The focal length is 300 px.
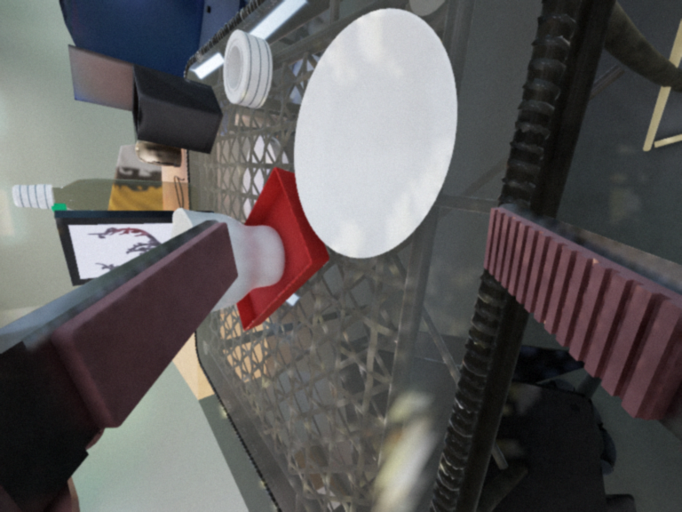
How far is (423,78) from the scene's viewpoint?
16.3 centimetres

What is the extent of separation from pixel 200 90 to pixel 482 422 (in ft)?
1.710

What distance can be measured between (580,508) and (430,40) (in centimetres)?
62.2

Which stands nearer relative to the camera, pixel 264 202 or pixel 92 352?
pixel 92 352

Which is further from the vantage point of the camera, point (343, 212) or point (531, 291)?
point (343, 212)

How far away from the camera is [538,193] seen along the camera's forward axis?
165mm

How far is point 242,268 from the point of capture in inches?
10.78

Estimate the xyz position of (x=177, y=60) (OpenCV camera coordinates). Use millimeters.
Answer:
(-605, -723, 1091)

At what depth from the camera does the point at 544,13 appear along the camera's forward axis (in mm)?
125

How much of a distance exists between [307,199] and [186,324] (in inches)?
7.77

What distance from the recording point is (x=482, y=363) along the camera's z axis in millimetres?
163

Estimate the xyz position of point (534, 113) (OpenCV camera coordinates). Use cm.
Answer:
(8.6, -6.3, 13.1)

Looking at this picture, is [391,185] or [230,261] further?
[391,185]

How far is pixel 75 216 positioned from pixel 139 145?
1255mm

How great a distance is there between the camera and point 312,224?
0.250m

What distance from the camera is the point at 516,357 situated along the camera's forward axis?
0.194m

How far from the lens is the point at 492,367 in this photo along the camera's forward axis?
191 mm
